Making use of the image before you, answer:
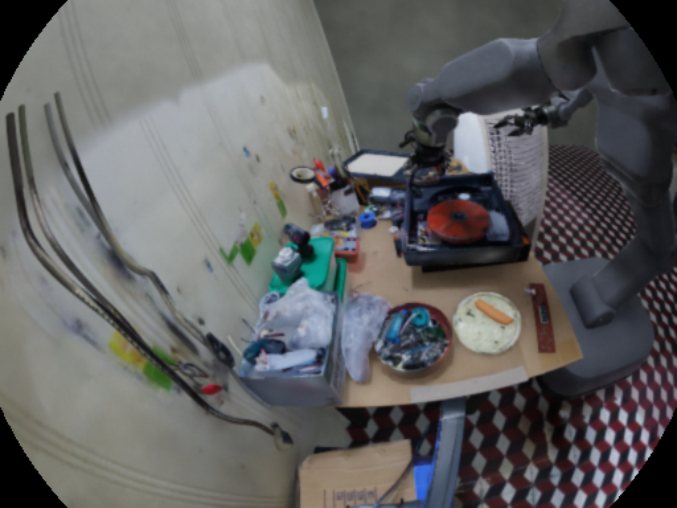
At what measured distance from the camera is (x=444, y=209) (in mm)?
603

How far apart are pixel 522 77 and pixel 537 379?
102.8 cm

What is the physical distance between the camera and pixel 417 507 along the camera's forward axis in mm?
281

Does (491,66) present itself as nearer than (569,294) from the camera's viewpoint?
Yes

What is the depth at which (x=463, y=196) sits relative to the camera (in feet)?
2.077

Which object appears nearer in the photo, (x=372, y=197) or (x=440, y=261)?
(x=440, y=261)

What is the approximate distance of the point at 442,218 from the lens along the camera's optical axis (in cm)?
57.9

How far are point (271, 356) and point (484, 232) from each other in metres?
0.498

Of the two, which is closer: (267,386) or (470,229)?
(267,386)

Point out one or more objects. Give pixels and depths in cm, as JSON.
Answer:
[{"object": "translucent plastic bag", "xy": [369, 324], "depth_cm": 46.8}, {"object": "desoldering pump", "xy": [336, 151], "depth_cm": 80.5}, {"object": "magnifier stand", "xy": [302, 175], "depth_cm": 69.1}]

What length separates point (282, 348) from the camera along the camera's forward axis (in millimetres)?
396

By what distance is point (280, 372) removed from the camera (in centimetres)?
34.8

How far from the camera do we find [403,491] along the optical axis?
34.9 centimetres

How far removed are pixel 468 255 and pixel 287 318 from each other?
38.5cm

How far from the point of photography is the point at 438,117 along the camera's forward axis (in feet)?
1.182

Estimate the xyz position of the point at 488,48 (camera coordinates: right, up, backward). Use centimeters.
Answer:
(18.6, 25.5, -20.5)

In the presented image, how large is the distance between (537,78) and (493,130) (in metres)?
0.756

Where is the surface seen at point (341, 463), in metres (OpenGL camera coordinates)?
(0.007, -0.458, -0.428)
